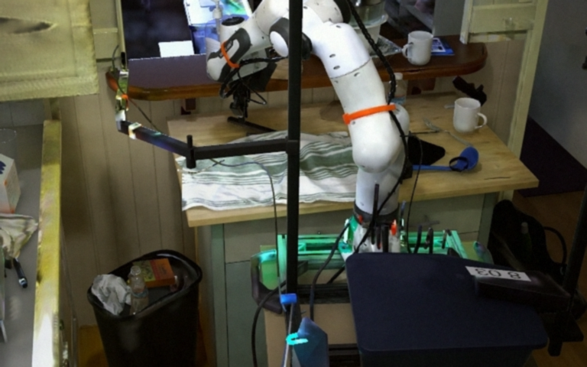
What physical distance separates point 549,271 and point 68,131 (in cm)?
196.7

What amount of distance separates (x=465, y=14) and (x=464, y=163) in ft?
2.250

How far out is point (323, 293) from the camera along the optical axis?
6.697ft

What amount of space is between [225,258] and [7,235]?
24.02 inches

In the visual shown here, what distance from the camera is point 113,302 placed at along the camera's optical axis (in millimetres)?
2546

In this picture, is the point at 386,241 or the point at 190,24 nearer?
the point at 386,241

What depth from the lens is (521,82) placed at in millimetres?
3113

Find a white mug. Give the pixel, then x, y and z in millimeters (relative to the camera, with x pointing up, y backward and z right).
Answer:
(420, 46), at (462, -2750, 428)

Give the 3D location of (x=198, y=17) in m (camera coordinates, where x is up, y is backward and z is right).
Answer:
(0.851, -4.184, -0.487)

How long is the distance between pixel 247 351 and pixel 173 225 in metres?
0.697

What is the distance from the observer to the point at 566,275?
6.168 feet

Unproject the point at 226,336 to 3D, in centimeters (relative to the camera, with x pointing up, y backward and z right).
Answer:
(-47.6, -254.1, -20.8)

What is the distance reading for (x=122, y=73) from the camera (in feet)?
6.681

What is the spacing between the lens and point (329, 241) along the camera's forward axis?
2234 millimetres

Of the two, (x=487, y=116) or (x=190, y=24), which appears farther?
(x=190, y=24)

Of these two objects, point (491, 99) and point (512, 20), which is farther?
point (491, 99)

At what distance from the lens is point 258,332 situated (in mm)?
2563

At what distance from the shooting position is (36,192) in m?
2.388
